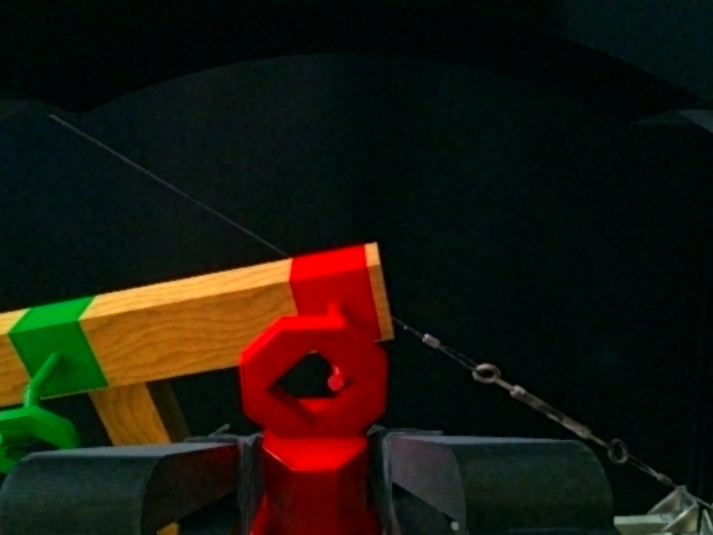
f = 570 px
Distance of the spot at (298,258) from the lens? about 229 millimeters
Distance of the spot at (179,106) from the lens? about 303 millimeters
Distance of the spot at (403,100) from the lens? about 310 millimeters
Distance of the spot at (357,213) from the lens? about 337 millimeters
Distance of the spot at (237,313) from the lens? about 218 millimeters
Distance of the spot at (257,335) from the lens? about 223 millimeters
